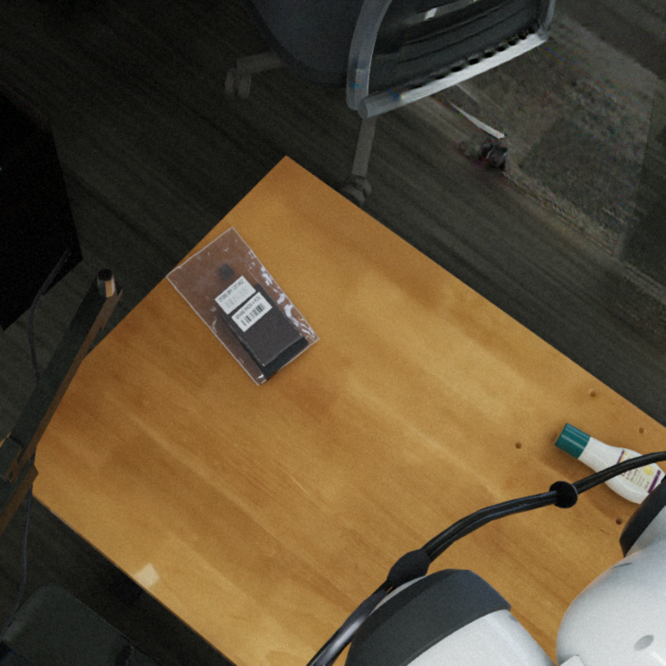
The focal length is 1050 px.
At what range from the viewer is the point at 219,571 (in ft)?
4.22

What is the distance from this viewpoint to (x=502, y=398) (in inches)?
55.80

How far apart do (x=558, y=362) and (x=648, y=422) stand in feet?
0.47

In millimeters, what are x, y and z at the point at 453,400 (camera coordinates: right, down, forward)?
(162, 90, 1409)

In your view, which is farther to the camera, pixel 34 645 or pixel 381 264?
pixel 381 264

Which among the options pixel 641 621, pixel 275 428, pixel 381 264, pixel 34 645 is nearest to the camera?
pixel 641 621

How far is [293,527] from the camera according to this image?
1317 mm

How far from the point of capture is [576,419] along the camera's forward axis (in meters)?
1.42

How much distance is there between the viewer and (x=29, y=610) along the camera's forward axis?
1.19 m

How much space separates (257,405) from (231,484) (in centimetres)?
11.1

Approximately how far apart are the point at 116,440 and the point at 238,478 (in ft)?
0.54

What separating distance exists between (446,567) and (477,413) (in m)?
0.21

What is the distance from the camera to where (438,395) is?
1410 millimetres

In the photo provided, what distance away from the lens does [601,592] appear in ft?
1.95

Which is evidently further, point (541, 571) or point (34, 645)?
point (541, 571)

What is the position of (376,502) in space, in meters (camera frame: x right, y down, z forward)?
(0.056, 0.216, 1.341)

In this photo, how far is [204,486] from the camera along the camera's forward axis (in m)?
1.33
